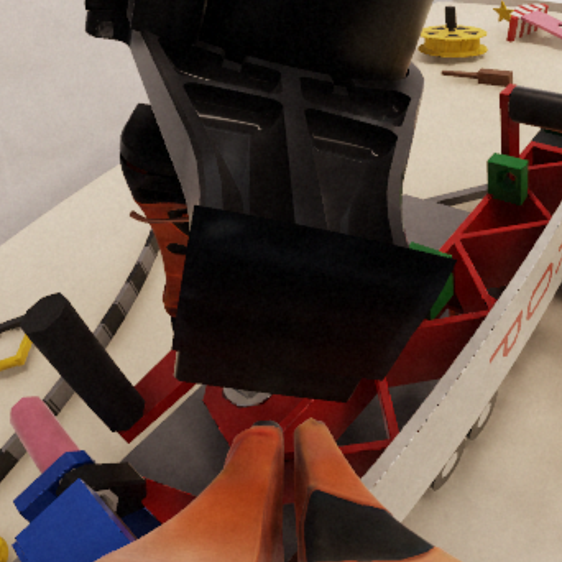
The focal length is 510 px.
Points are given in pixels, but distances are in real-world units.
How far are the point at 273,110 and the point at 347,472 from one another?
0.206 ft

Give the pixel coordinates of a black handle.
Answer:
(114, 405)

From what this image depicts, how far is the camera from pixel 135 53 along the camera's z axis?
85 mm

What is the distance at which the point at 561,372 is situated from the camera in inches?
7.66

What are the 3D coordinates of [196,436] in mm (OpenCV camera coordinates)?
(-35, 64, 199)

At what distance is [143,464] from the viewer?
0.194 m

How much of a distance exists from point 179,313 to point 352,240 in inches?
0.65

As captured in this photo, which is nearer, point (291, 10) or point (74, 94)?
point (291, 10)

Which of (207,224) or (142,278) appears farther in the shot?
(142,278)

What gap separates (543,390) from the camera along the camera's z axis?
0.627ft

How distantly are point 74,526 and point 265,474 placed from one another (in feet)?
0.136

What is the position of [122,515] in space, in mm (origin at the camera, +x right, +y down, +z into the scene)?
(-46, 67, 129)

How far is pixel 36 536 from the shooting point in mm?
87

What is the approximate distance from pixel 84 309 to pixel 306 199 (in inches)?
12.00

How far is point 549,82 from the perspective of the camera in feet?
1.345

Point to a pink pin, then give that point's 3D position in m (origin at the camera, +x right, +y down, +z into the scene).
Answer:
(41,434), at (-0.073, 0.046, 0.138)

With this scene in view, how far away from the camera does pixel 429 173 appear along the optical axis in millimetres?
336

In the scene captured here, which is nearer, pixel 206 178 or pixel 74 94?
pixel 206 178

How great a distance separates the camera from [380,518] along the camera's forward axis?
2.75 inches
